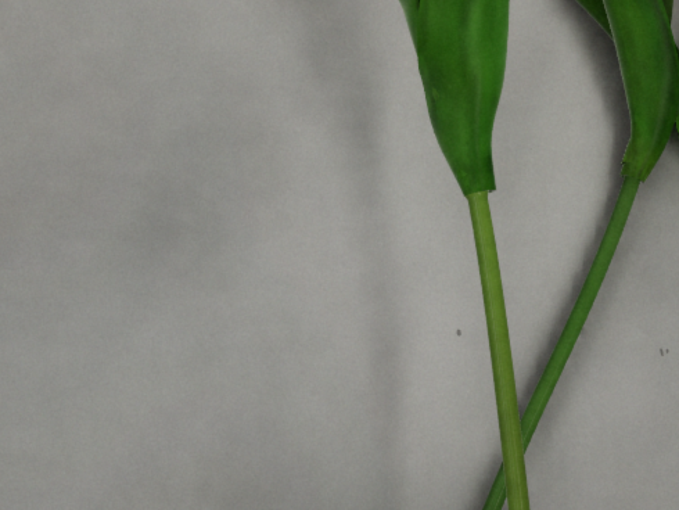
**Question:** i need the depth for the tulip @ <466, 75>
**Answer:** 7.5 inches.

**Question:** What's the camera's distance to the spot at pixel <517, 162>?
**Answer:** 10.7 inches.

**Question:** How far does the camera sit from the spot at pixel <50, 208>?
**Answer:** 10.7 inches.

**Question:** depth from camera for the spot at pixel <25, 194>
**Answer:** 10.7 inches.

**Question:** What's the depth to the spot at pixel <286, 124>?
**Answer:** 10.9 inches.

